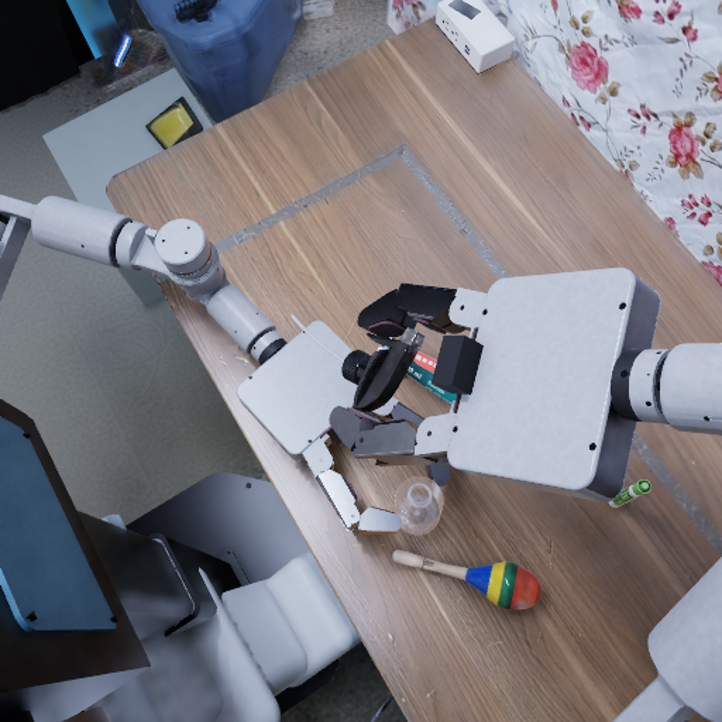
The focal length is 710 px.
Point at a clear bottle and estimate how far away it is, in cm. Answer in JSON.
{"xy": [419, 495], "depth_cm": 97.0}
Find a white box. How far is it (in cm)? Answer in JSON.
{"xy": [457, 19], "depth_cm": 123.9}
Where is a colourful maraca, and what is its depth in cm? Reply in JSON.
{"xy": [490, 578], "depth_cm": 91.6}
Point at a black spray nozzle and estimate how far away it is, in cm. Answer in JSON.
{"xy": [370, 392], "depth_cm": 66.2}
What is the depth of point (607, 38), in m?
1.055
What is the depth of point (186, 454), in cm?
192.3
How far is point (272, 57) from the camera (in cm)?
222.0
